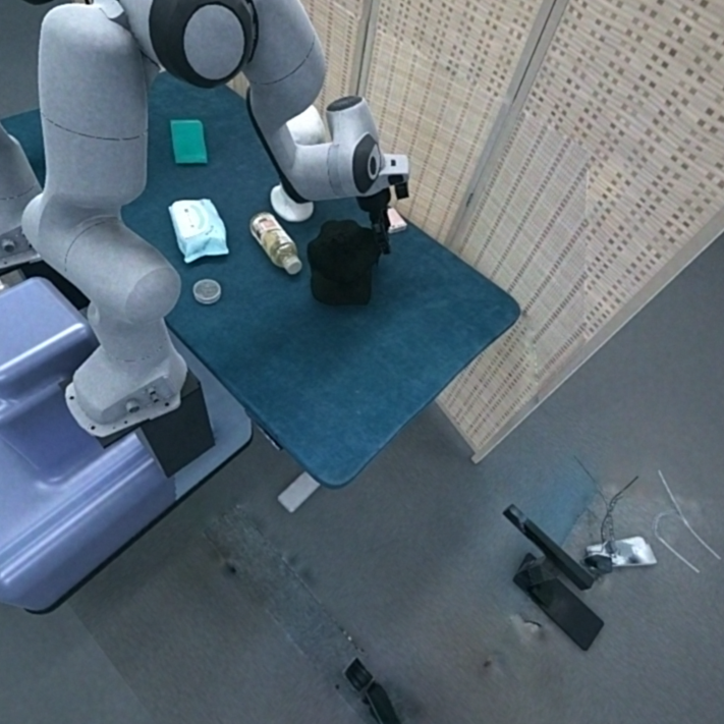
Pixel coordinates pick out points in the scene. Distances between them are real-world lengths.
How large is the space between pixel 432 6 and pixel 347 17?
0.999 feet

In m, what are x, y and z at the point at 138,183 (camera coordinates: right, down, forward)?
(-0.279, -0.224, 0.584)

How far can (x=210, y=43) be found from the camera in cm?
46.6

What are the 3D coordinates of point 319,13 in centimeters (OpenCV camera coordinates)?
(-12.2, -99.7, 134.3)

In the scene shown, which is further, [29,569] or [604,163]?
[29,569]

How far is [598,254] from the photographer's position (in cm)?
102.1

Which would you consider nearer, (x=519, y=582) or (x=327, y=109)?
(x=327, y=109)

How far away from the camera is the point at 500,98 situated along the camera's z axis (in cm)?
108.2

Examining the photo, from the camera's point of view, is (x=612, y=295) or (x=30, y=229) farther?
(x=612, y=295)

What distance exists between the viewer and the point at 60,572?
1096 millimetres

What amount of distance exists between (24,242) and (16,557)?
69.5cm

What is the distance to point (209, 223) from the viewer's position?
1.126 m

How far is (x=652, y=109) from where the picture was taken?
0.831 metres

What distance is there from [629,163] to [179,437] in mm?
1079

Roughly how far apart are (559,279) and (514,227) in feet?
0.572

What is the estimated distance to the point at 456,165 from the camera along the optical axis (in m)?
1.266

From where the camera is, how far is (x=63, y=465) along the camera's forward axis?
1137 millimetres
